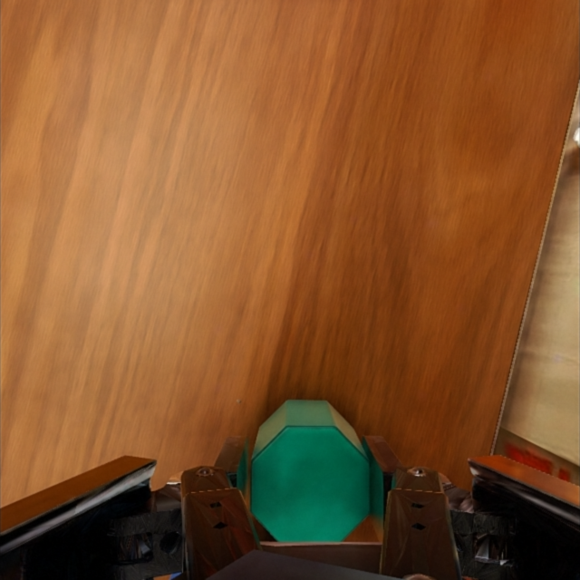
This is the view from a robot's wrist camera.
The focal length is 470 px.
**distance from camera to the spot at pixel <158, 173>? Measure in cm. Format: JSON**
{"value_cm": 19}

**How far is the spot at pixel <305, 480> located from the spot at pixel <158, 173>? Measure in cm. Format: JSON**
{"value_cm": 13}

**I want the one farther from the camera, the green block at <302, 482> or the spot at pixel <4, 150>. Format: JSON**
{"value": "spot at pixel <4, 150>"}

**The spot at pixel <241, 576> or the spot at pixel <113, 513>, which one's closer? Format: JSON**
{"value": "spot at pixel <241, 576>"}

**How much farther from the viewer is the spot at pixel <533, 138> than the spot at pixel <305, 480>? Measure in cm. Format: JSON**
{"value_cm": 4}

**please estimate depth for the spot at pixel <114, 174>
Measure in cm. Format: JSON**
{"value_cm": 19}

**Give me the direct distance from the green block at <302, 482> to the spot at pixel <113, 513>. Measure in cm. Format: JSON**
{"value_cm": 6}

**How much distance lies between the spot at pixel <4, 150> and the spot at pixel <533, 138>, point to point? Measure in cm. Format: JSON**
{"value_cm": 21}

